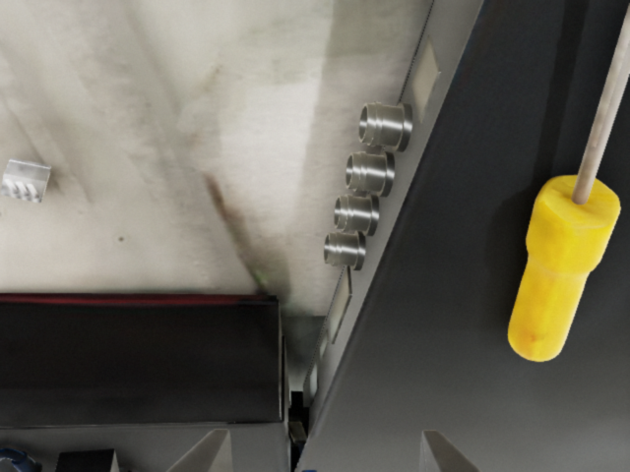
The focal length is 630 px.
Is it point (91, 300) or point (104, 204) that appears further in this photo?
point (91, 300)

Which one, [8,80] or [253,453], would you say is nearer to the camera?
[8,80]

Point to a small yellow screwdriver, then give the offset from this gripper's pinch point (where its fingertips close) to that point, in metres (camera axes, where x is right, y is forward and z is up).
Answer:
[566,244], offset (0.046, 0.009, 0.038)

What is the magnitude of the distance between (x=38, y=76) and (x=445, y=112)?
0.10m

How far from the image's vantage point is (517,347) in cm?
15.8

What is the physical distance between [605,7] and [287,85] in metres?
0.08

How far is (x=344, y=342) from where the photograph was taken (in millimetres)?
203

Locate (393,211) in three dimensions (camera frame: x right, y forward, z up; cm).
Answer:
(2.0, 15.9, 0.6)

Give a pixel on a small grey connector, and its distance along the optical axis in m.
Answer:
[18, 173], 0.175 m

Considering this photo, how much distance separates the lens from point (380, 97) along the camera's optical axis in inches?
6.51

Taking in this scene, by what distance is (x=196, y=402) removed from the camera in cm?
21.4

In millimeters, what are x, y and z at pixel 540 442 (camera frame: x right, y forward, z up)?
(82, 231, -75)

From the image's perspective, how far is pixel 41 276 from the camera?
217 millimetres

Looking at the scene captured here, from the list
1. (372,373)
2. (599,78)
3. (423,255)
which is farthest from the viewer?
(372,373)

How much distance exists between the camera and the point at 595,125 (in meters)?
0.11

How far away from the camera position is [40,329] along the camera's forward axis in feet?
0.71

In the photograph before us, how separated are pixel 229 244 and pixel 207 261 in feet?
0.04

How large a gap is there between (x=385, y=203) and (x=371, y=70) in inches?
1.35

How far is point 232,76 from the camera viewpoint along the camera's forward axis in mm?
159
